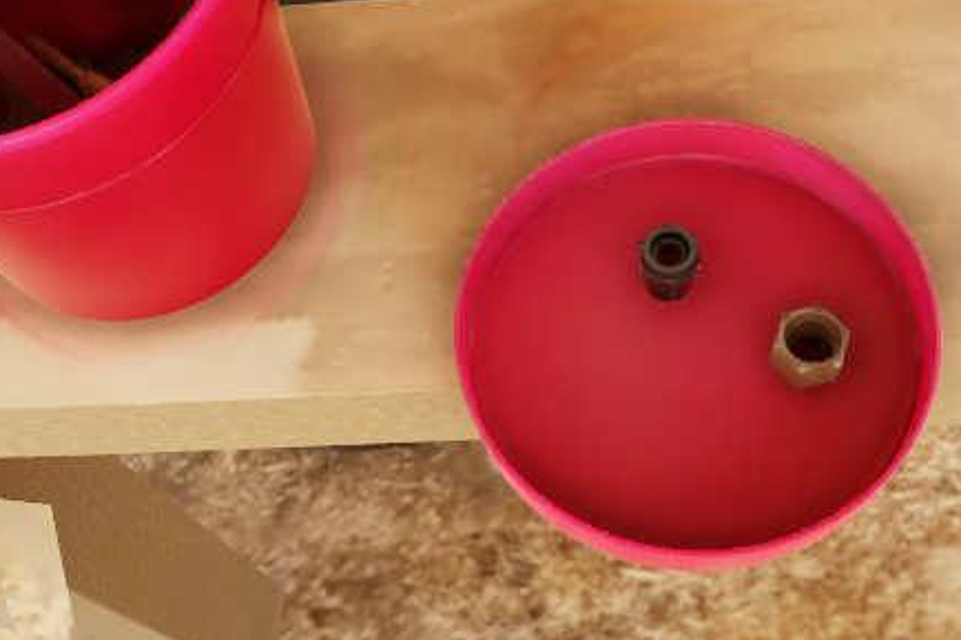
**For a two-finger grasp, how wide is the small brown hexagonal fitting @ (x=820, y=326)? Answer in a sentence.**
That'd be about 17 millimetres.

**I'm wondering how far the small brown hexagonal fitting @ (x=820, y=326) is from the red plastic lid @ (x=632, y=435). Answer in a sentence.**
They're about 55 millimetres apart.

